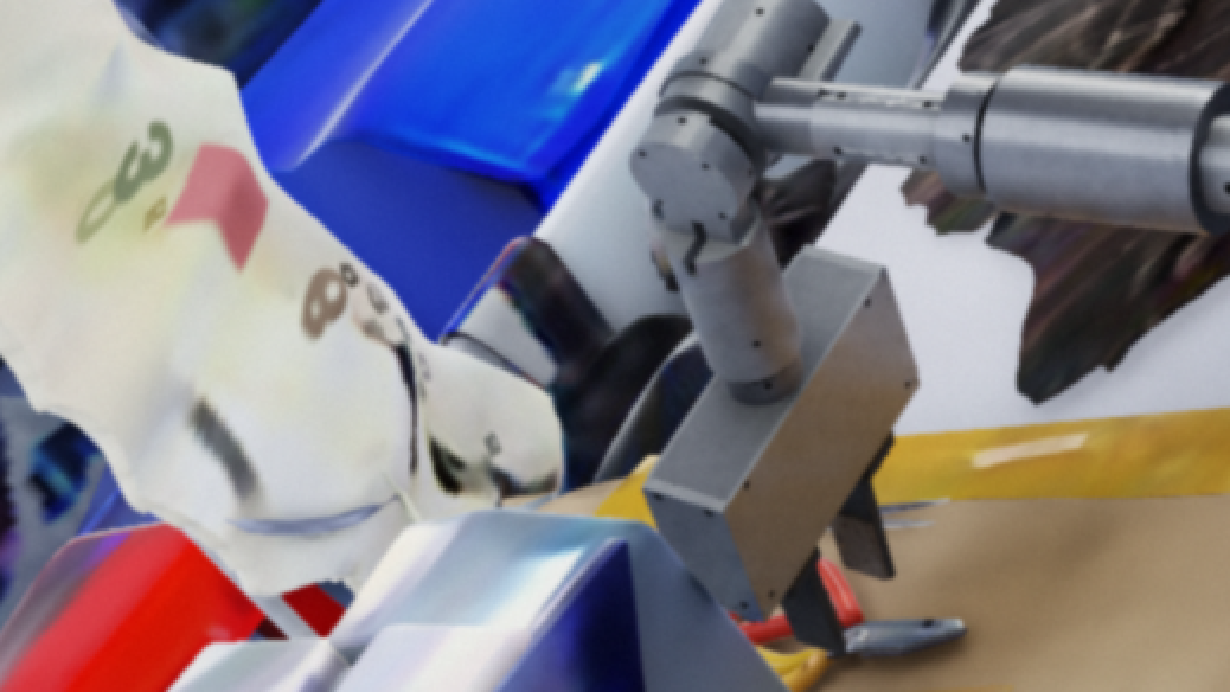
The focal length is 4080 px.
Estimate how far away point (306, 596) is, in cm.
349.5
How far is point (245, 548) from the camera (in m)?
2.00
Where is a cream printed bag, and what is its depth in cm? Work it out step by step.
Pixel: (20, 150)
Endpoints: (76, 423), (298, 205)
Apparent size = √((298 − 76)² + (423 − 205)²) = 311 px
Real size ≈ 15.8 cm
Distance from the camera = focal length × real size ÷ apparent size = 4080 × 15.8 ÷ 311 = 207.3 cm
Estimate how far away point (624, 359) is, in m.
2.56
